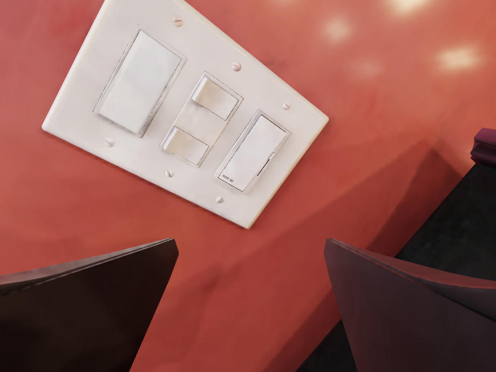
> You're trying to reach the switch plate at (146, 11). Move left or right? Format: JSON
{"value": "left"}
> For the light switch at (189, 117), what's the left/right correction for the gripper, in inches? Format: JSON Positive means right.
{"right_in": -1.9}
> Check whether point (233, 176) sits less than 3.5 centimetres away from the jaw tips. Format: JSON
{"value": false}
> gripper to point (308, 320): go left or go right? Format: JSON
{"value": "right"}
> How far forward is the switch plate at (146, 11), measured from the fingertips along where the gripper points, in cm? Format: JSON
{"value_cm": 9.8}
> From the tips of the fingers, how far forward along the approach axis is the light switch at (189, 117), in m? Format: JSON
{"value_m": 0.086}
